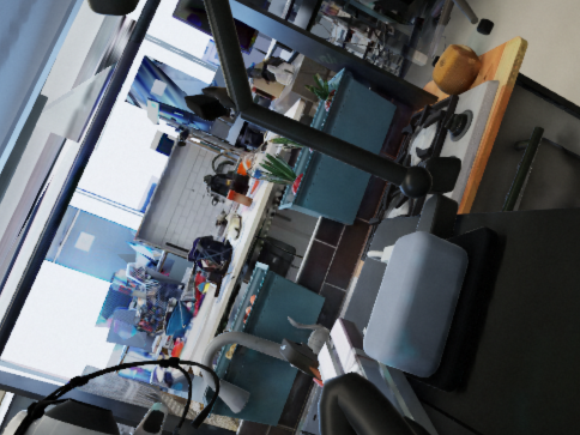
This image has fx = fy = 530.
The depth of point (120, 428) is 83.0 cm.
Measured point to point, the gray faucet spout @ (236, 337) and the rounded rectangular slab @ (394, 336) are 54.1 cm apart.
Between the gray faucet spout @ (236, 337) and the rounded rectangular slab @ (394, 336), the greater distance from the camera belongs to the gray faucet spout.
